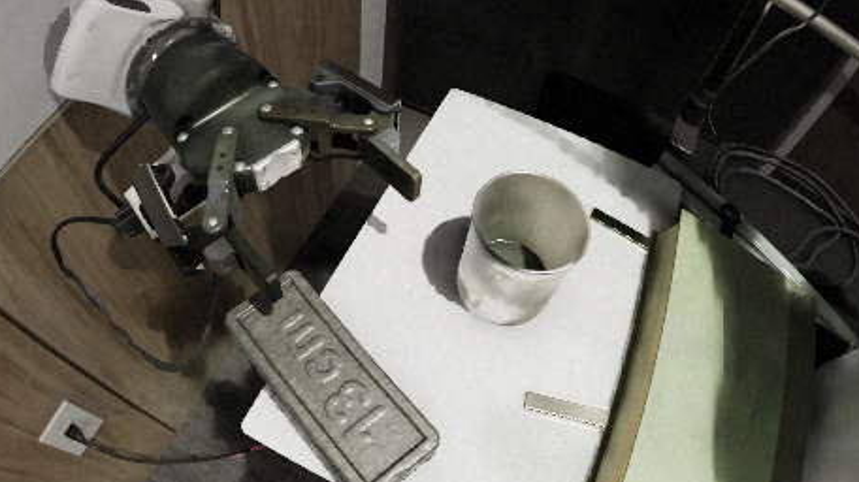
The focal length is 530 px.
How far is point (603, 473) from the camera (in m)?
0.25
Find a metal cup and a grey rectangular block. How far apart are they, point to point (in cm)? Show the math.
Metal cup: at (545, 228), depth ~ 29.9 cm
Grey rectangular block: at (330, 358), depth ~ 26.6 cm
Difference in the image plane ~ 14.2 cm
Depth difference = 29.9 - 26.6 = 3.3 cm
Distance = sqrt(difference in the image plane**2 + depth difference**2) = sqrt(14.2**2 + 3.3**2) = 14.6 cm
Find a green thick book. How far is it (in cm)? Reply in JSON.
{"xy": [726, 473], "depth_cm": 22.9}
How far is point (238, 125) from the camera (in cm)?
28.1
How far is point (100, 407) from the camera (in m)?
0.83
